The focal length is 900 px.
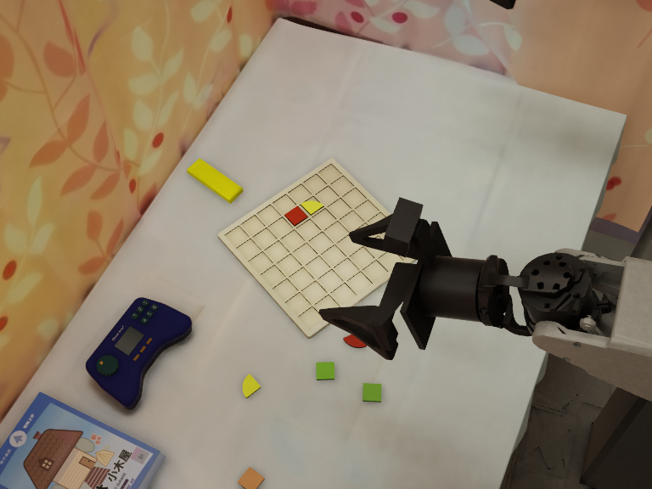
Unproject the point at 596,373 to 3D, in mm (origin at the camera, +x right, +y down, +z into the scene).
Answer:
(234, 112, 781)

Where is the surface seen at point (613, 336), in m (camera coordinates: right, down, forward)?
(0.234, 0.075, 0.736)

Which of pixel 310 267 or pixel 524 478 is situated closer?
pixel 310 267

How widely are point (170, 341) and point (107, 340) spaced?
84 millimetres

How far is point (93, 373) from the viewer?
118.7cm

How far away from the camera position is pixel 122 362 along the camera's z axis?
1.199 metres

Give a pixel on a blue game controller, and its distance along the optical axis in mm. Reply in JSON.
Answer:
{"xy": [129, 338], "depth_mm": 1213}

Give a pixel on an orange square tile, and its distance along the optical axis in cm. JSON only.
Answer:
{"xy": [249, 476], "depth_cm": 114.8}

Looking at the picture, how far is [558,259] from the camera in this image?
0.785 m

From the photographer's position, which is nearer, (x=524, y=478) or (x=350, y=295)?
(x=350, y=295)

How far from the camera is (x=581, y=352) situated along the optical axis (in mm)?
759

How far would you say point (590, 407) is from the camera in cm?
171.3

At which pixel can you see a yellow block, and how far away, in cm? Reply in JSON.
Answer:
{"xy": [232, 192], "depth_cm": 137.3}

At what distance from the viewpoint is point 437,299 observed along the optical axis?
0.815 metres

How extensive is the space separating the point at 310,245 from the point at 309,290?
0.242 ft

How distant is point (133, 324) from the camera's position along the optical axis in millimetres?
1223

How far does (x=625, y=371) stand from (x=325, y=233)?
2.100ft

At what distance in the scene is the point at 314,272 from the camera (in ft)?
4.278

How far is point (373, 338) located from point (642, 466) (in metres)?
0.834

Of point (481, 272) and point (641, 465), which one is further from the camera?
point (641, 465)
